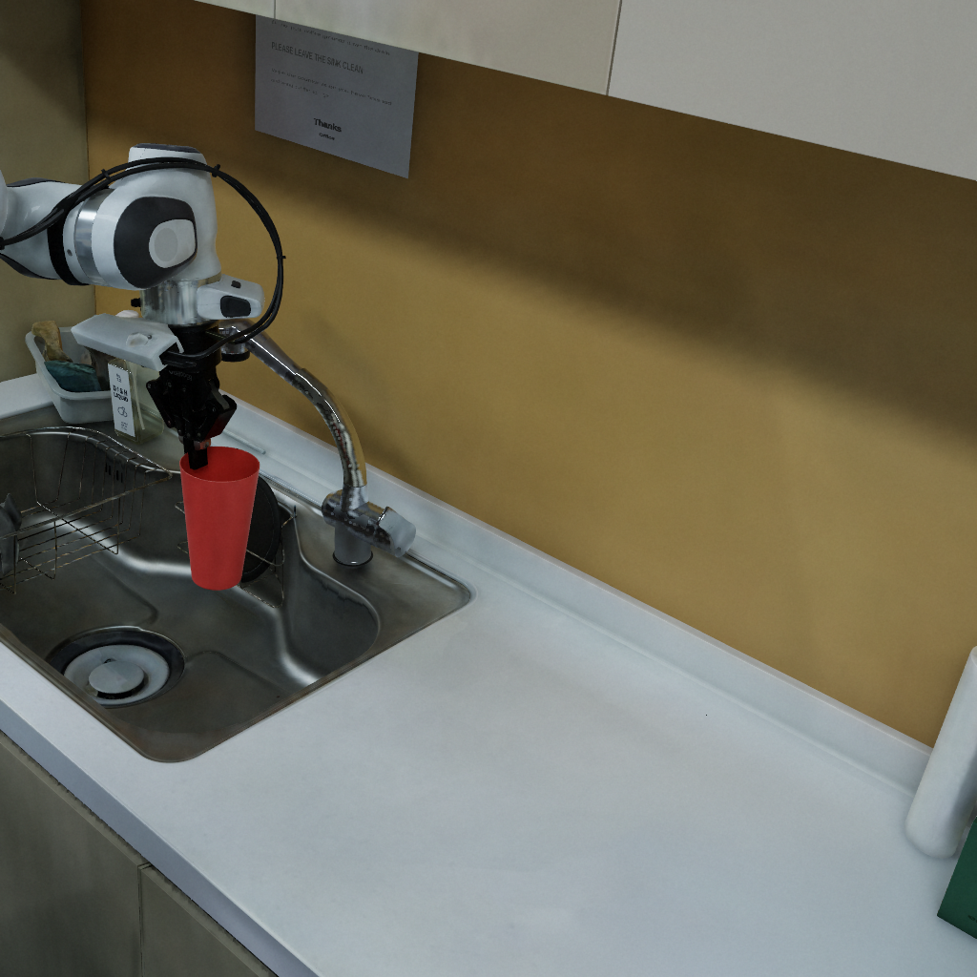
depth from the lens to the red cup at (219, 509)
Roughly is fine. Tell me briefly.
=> The depth is 4 feet.
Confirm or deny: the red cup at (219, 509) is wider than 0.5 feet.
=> no
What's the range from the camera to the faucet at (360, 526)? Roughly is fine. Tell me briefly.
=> The depth is 5 feet.
